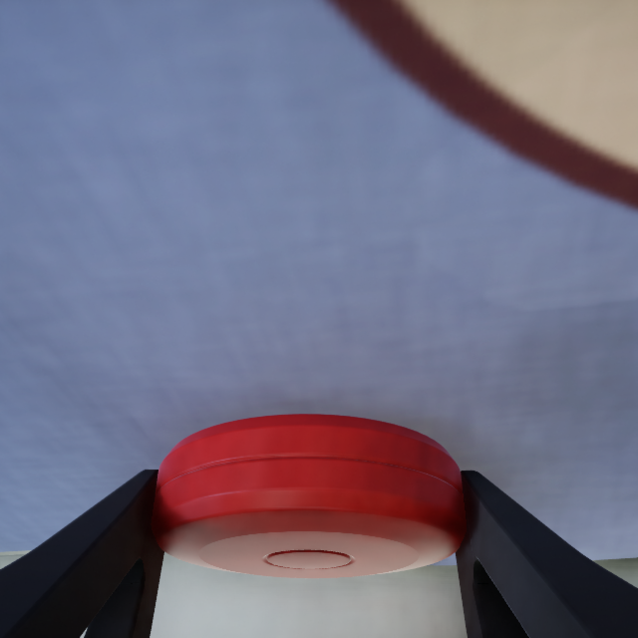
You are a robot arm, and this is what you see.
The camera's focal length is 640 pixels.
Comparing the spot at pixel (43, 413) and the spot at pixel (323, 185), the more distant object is the spot at pixel (43, 413).
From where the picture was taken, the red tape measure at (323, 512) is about 8.6 centimeters away.
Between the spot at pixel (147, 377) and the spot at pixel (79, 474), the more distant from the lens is the spot at pixel (79, 474).
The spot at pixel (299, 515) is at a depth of 8.7 centimeters.
